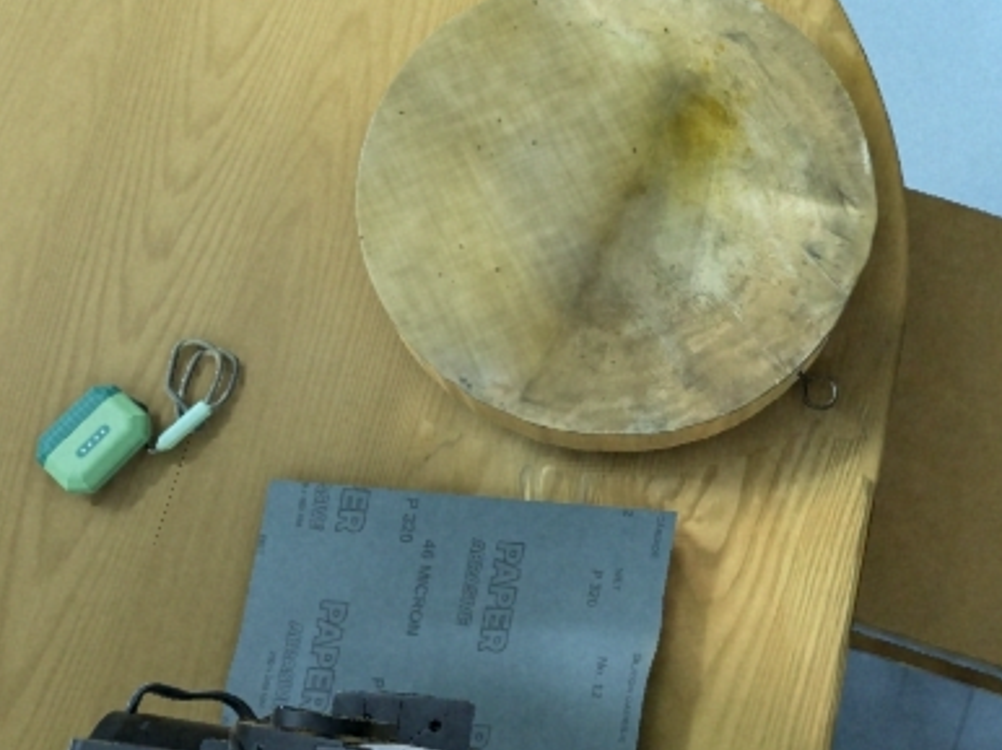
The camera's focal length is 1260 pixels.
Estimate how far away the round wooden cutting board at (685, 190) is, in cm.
74.0
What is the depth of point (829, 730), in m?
0.695
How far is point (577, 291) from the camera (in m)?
0.723
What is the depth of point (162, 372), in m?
0.762
